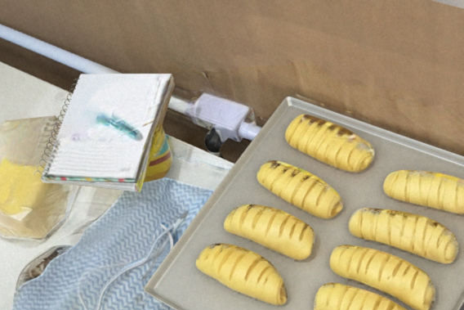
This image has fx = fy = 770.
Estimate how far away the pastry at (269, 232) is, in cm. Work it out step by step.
Physical size ≈ 5.3 cm
Edges: (264, 246), (279, 209)
Apparent size = sqrt((279 - 264)^2 + (246 - 209)^2) = 40 px
Distance = focal length * physical size / apparent size = 770 * 5.3 / 40 = 102.0 cm
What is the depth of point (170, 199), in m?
1.186
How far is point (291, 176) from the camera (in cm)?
106.5
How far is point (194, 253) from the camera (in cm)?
107.0
